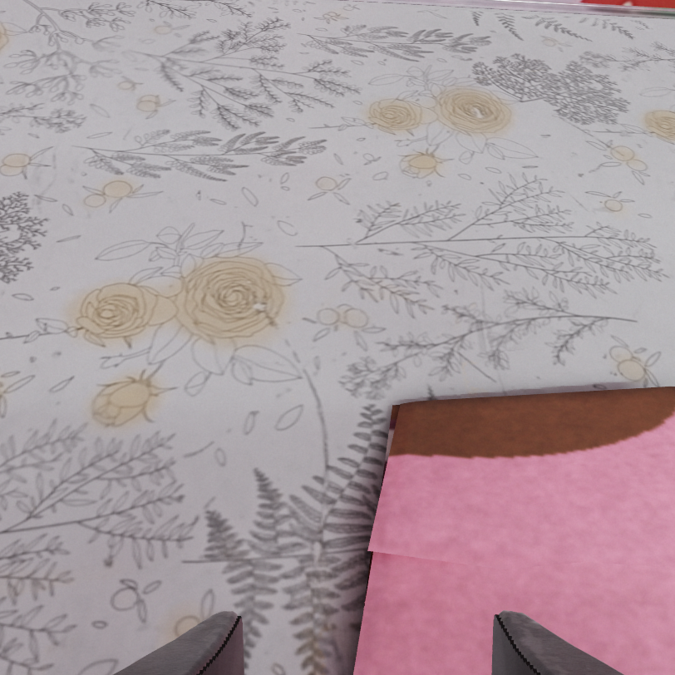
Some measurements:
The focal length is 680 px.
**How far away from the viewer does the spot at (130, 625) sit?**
18.9 cm.

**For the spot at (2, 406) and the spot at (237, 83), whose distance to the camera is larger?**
The spot at (237, 83).

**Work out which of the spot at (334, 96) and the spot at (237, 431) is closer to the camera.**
The spot at (237, 431).

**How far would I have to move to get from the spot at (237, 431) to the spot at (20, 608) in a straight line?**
7.8 cm.

